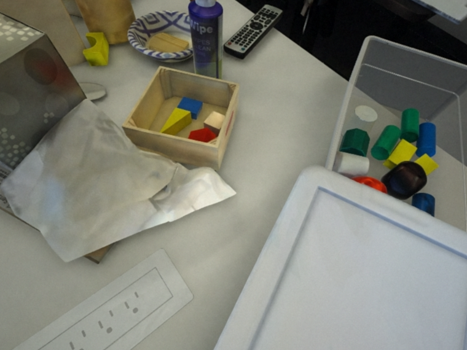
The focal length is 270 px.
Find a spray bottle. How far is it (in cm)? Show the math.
Location: (209, 51)
Opposite edges: (191, 39), (222, 39)
Size in pixels = 222 − 191 = 31 px
True size ≈ 4.8 cm
Distance = focal length × true size / size in pixels = 270 × 4.8 / 31 = 41.8 cm
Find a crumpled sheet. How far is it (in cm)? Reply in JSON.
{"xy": [115, 194], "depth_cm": 30.3}
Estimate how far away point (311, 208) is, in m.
0.261
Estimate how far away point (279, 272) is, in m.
0.229
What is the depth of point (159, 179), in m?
0.332
